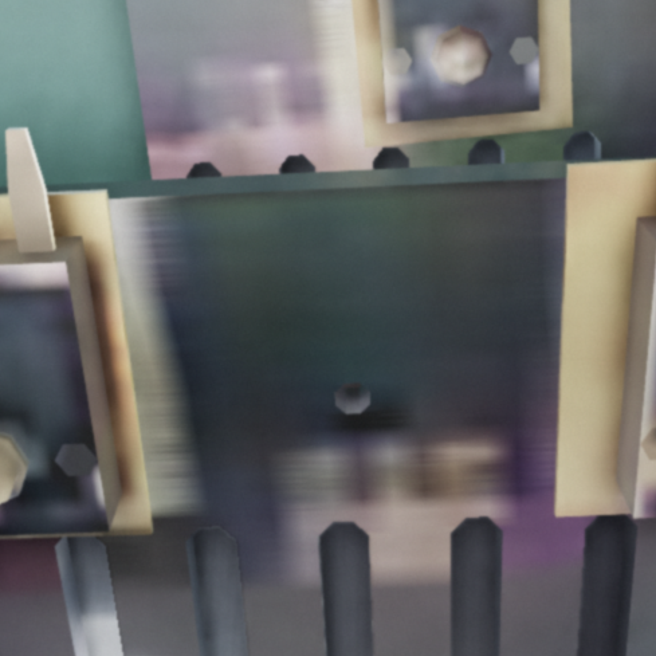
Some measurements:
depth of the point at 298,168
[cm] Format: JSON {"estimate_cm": 11.7}
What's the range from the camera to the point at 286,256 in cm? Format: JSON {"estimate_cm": 7.1}
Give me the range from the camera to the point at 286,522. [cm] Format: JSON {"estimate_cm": 8.1}
